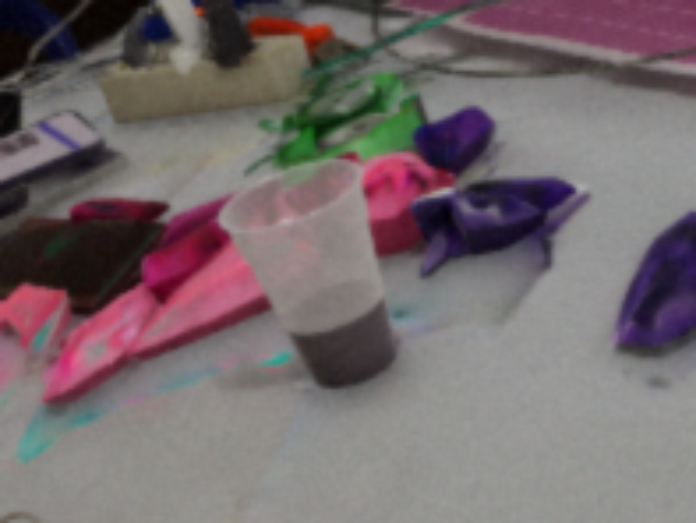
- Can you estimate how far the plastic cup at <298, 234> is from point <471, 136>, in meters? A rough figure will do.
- 0.3 metres
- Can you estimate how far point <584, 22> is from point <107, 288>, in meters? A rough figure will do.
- 0.4 metres
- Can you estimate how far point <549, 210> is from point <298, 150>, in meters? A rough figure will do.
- 0.2 metres
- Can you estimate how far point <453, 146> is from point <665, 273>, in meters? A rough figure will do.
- 0.3 metres
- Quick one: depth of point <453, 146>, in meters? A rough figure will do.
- 1.2 metres
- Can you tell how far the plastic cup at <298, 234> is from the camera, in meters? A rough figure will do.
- 1.0 metres
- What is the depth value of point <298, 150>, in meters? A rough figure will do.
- 1.3 metres
